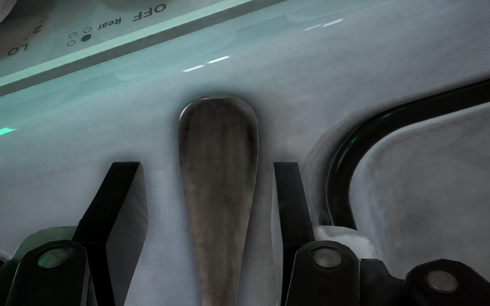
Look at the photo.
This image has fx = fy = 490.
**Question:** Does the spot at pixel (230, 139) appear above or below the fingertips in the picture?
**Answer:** above

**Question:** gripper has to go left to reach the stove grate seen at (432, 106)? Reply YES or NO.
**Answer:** NO

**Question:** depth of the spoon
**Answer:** 5.5 in

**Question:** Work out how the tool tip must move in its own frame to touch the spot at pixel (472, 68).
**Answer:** 2.8 in to the right, then 1.2 in up, then 0.6 in forward

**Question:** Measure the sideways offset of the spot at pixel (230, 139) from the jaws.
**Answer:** 0.2 in to the right

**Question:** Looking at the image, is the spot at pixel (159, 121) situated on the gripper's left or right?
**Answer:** left

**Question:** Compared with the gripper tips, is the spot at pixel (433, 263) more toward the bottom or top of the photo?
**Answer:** bottom

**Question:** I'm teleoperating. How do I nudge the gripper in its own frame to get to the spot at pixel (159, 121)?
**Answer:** 0.6 in to the left, then 0.6 in up, then 0.6 in forward

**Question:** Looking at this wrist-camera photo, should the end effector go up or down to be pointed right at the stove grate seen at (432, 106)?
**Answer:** up

